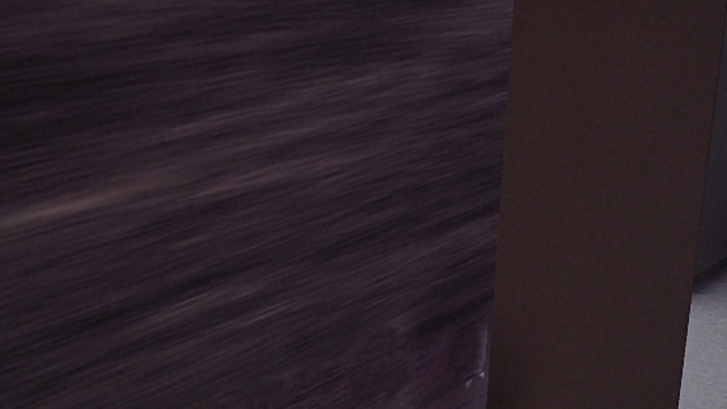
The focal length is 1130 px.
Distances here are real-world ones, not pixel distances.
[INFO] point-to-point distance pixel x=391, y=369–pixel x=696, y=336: 1578 millimeters
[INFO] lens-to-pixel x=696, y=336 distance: 2112 millimeters
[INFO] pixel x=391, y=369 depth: 664 millimeters
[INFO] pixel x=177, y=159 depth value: 499 millimeters
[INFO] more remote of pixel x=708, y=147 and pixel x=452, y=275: pixel x=708, y=147
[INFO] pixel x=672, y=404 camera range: 1019 millimeters
